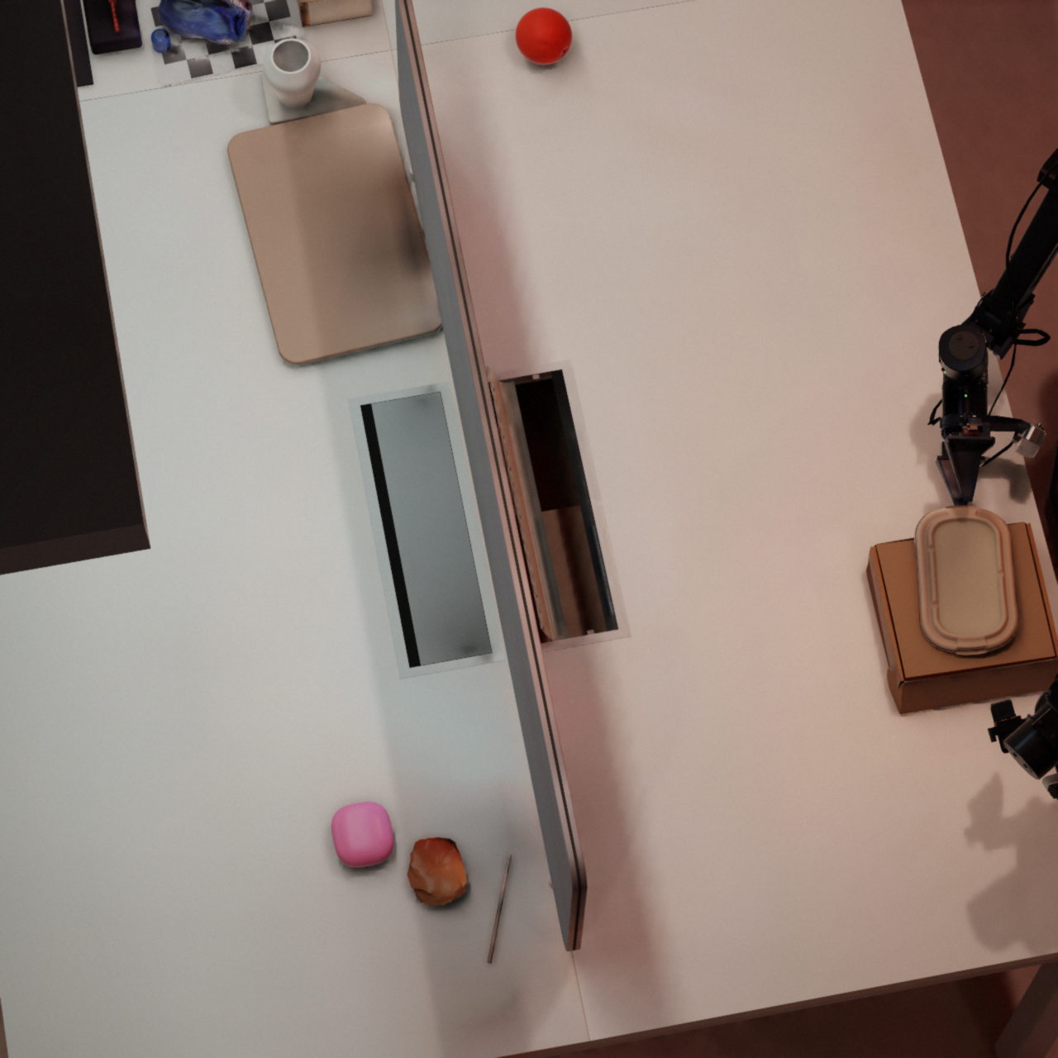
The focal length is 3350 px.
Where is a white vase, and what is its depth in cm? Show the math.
Location: (293, 59)
Edges: (272, 86), (319, 54)
Size in the image = √((319 - 272)² + (86 - 54)²) = 57 px
Actual size ≈ 7.6 cm
Depth = focal length · actual size / size in the image = 3350 · 7.6 / 57 = 446.7 cm
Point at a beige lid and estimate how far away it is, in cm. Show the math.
Location: (963, 571)
Edges: (962, 505), (971, 655)
Size in the image = √((971 - 962)² + (655 - 505)²) = 150 px
Actual size ≈ 20.0 cm
Depth = focal length · actual size / size in the image = 3350 · 20.0 / 150 = 446.7 cm
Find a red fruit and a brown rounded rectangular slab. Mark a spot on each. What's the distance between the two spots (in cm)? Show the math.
Red fruit: pixel (545, 35), depth ≈ 450.8 cm
Brown rounded rectangular slab: pixel (369, 239), depth ≈ 445.2 cm
Offset across the image ≈ 36.5 cm
Depth offset = 450.8 - 445.2 = 5.6 cm
Distance = √(offset across the image² + depth offset²) = √(36.5² + 5.6²) = 36.9 cm
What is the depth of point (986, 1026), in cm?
483.6
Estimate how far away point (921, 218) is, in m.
4.484
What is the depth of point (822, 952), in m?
4.107
